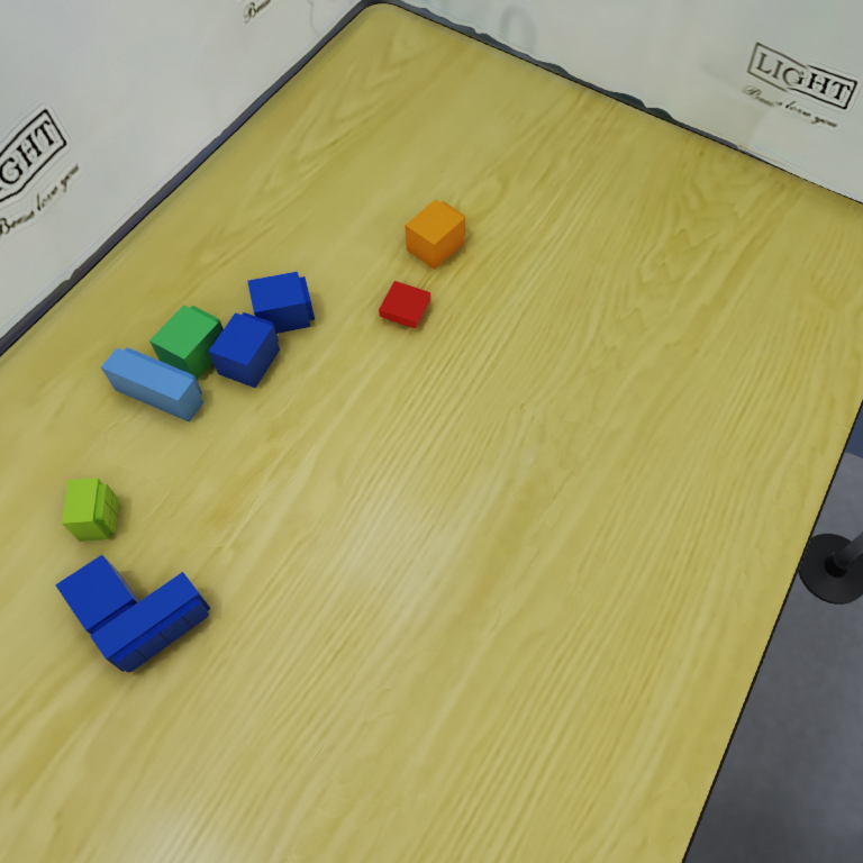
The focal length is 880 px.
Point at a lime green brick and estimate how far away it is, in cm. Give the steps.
Position in the image: (81, 516)
Edges: (87, 540), (94, 477)
Apparent size = sqrt((94 - 87)**2 + (540 - 477)**2) = 63 px
Physical size ~ 4.4 cm
Depth = focal length * physical size / apparent size = 880 * 4.4 / 63 = 61.5 cm
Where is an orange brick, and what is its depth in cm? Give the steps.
Position in the image: (442, 236)
Edges: (412, 253), (459, 212)
Apparent size = sqrt((459 - 412)**2 + (253 - 212)**2) = 62 px
Physical size ~ 5.3 cm
Depth = focal length * physical size / apparent size = 880 * 5.3 / 62 = 75.2 cm
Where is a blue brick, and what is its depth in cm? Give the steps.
Position in the image: (106, 590)
Edges: (72, 610), (122, 577)
Apparent size = sqrt((122 - 72)**2 + (610 - 577)**2) = 60 px
Physical size ~ 3.6 cm
Depth = focal length * physical size / apparent size = 880 * 3.6 / 60 = 52.8 cm
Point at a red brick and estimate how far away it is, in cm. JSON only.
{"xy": [411, 309], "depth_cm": 70.0}
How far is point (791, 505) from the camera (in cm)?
66.1
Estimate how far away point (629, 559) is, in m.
0.63
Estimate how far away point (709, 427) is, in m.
0.69
